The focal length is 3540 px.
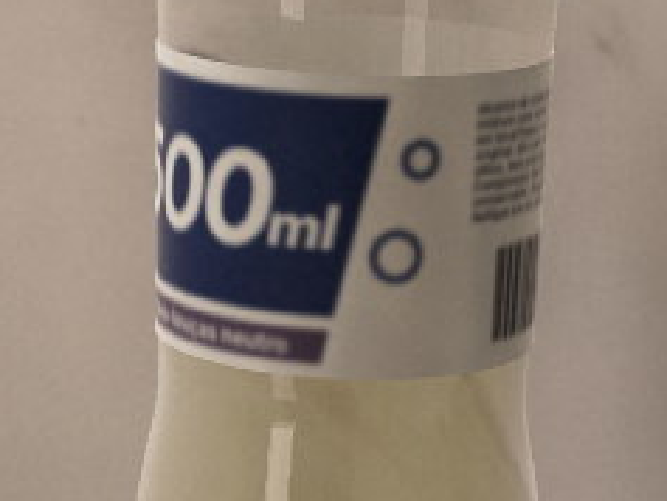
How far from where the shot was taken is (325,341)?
0.50m

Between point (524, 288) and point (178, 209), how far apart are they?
0.05 meters

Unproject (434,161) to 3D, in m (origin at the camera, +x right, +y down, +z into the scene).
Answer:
(0.014, -0.012, 0.497)

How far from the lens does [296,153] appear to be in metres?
0.49

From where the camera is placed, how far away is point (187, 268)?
1.673 ft

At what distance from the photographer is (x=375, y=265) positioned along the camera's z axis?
0.50 metres

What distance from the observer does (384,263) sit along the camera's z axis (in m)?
0.50

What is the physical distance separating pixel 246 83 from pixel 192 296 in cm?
3.4

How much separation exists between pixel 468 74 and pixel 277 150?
2.9 cm

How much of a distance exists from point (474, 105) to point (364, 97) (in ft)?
0.05

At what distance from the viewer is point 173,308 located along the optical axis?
1.689 feet

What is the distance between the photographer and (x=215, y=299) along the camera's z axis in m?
0.51

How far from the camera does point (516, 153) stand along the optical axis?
0.51 m

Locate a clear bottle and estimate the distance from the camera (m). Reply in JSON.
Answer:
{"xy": [277, 189], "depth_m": 0.497}

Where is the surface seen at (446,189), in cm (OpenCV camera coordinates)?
(1.6, -0.9, 49.8)
